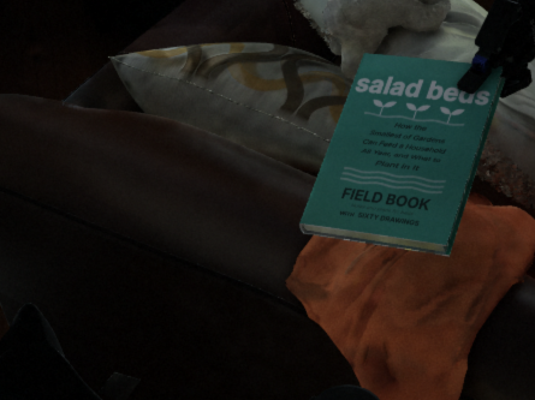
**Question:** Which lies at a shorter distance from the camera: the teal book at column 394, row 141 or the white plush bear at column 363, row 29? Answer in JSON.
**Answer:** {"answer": "teal book"}

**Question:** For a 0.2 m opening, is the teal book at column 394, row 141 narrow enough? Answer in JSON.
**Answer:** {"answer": true}

